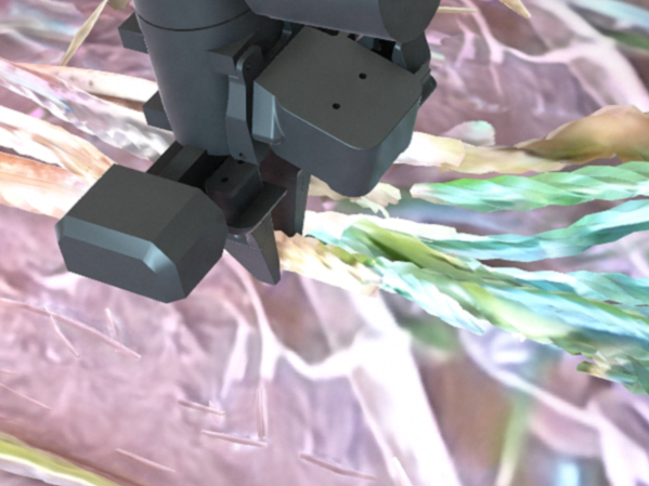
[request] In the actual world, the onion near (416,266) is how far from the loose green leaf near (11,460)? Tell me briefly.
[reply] Somewhere around 7.6 in.
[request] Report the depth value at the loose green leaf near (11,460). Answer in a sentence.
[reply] The camera is 37.1 in from the loose green leaf near (11,460).
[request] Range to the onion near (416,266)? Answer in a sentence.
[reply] It's 37.0 in away.
